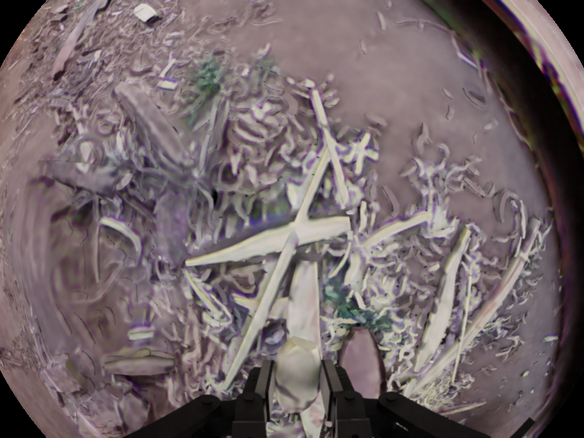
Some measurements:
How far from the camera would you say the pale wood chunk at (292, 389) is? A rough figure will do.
11 cm
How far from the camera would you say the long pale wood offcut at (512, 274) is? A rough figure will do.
14 cm
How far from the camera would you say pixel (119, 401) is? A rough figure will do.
11 cm
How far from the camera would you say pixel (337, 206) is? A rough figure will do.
20 cm
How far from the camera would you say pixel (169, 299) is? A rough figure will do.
19 cm
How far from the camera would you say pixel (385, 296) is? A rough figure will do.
20 cm
